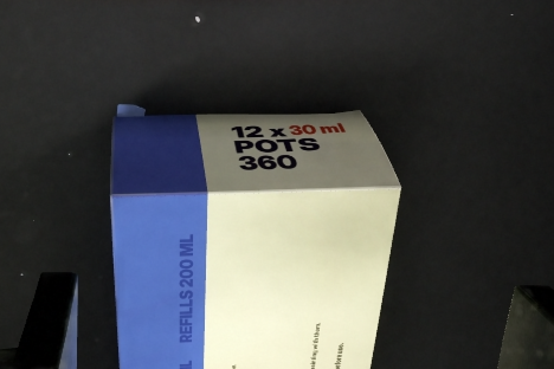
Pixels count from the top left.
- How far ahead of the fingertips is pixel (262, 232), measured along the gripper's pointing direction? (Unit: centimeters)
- 3.2 cm.
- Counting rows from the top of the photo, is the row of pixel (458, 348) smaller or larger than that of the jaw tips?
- Larger.
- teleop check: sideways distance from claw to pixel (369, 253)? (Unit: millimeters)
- Right 28 mm.
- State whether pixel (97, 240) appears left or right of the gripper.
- Left.
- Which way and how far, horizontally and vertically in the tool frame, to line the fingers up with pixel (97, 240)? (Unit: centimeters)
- Left 4.5 cm, down 2.0 cm.
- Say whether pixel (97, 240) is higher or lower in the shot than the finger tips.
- Higher.
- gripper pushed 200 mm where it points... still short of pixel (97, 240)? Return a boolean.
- False
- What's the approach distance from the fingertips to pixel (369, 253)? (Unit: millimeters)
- 34 mm.
